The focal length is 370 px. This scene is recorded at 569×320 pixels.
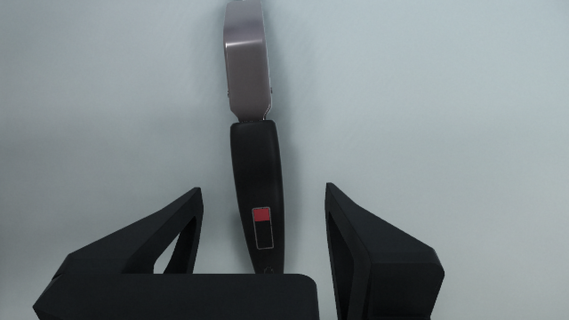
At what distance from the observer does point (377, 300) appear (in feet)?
0.342

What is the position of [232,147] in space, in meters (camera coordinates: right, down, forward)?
(-0.025, -0.006, 0.177)

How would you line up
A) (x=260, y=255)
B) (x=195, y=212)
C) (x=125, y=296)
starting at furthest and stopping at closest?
(x=260, y=255), (x=195, y=212), (x=125, y=296)

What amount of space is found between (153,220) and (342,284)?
77 millimetres

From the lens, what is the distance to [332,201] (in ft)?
0.499

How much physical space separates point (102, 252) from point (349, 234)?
2.96 inches

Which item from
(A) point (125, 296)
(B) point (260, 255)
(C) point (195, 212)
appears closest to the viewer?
(A) point (125, 296)

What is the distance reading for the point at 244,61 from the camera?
0.572 feet

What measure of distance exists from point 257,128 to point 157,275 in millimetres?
92

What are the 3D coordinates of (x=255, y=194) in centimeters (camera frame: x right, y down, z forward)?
(-1.4, 1.7, 18.0)

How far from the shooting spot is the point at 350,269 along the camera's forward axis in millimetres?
150

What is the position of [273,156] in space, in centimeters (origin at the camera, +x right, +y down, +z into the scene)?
(-0.5, -0.1, 17.7)

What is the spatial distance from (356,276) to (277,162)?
0.077 meters

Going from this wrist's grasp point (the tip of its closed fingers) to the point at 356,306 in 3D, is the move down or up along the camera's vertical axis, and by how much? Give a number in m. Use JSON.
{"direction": "down", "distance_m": 0.028}

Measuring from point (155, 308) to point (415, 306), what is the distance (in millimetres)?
71

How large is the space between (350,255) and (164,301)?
84 mm

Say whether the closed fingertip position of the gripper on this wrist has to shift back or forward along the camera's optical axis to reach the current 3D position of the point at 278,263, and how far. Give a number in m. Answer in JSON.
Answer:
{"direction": "forward", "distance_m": 0.019}

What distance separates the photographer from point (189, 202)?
6.08 inches

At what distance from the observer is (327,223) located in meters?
0.166

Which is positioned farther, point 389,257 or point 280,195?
point 280,195

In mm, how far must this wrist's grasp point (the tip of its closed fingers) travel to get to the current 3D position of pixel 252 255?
38

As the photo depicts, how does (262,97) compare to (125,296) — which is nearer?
(125,296)

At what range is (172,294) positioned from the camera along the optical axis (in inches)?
3.68

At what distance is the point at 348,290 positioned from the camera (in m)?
0.146

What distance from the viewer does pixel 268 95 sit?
0.176m

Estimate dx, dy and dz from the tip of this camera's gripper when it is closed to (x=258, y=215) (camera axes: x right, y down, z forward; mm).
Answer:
(-3, 11, 7)
